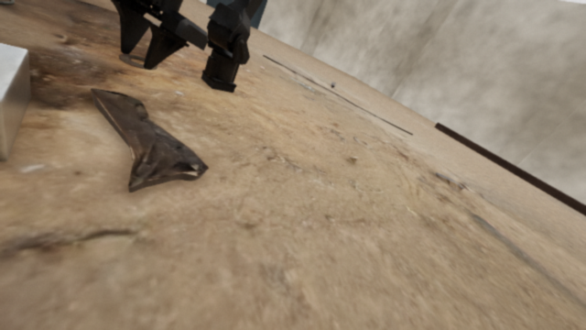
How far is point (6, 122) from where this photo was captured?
0.198m

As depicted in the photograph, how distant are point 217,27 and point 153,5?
0.494 ft

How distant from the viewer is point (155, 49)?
1.243 ft

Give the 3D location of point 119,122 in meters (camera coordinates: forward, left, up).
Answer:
(0.294, 0.214, 0.052)

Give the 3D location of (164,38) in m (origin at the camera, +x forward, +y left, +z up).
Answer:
(0.381, 0.205, 0.202)

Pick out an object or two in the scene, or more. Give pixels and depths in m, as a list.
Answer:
- dark brown crumpled strip [149, 152]: 0.271 m

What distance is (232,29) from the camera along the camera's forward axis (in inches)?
19.60

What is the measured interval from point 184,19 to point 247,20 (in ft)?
0.752

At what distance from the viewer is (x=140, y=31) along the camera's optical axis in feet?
1.361

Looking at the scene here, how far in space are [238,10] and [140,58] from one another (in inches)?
8.95

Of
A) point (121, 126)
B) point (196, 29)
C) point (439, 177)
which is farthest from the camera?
point (439, 177)

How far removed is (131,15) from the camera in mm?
392

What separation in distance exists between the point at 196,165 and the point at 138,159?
5.8 cm

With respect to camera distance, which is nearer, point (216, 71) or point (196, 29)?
point (196, 29)

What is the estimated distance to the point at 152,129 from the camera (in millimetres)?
311

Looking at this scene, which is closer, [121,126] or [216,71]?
[121,126]

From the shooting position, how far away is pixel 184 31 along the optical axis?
344 millimetres

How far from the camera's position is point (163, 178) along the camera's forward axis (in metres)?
0.247
